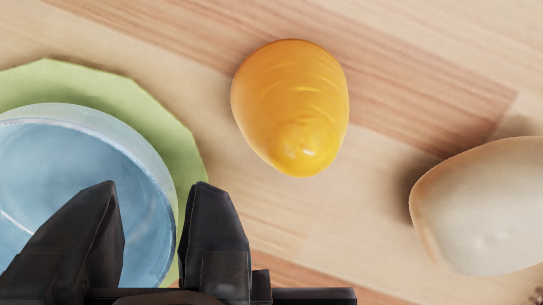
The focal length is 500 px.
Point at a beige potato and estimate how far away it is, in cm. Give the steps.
Location: (452, 202)
Endpoints: (487, 143), (533, 264)
Apparent span = sqrt((533 - 487)**2 + (264 - 143)**2) = 129 px
Real span ~ 3.8 cm
Depth = focal length * real span / apparent span = 500 * 3.8 / 129 = 14.7 cm
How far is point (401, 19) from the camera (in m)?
0.153
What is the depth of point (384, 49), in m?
0.157
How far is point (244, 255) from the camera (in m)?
0.111
